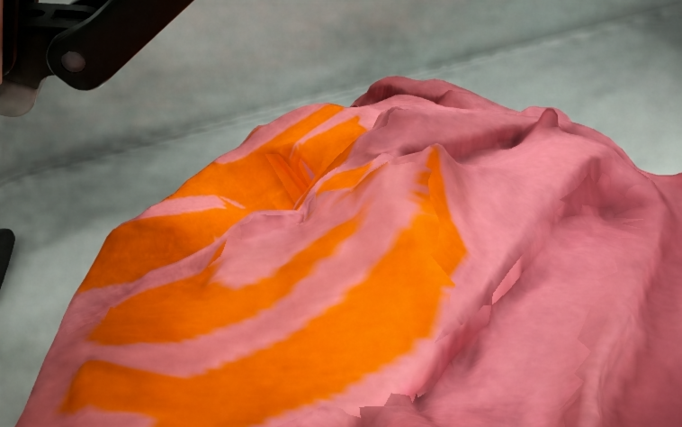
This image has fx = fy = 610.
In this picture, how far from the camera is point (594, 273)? Approximately 11.4 cm.
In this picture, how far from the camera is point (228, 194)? Approximately 17.9 cm.
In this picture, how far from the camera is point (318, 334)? Approximately 11.2 cm.
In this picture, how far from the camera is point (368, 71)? Approximately 26.6 cm.
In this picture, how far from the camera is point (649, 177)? Approximately 13.6 cm.
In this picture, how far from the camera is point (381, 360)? Approximately 10.5 cm.
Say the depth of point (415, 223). I'd say 11.2 cm.
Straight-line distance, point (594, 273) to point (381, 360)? Roughly 4.4 cm.
